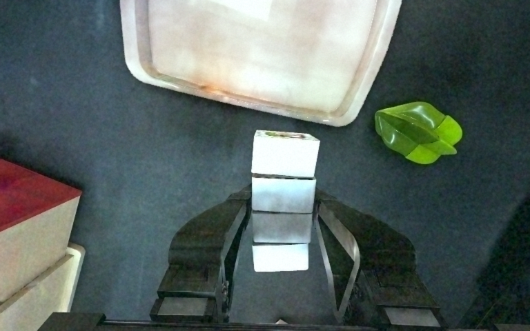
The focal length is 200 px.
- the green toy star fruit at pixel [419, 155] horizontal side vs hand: right
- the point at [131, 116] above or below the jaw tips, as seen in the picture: above
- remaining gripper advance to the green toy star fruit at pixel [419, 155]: 4 cm
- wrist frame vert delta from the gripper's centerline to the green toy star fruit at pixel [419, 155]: up: 1 cm
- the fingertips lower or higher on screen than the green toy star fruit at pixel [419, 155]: lower
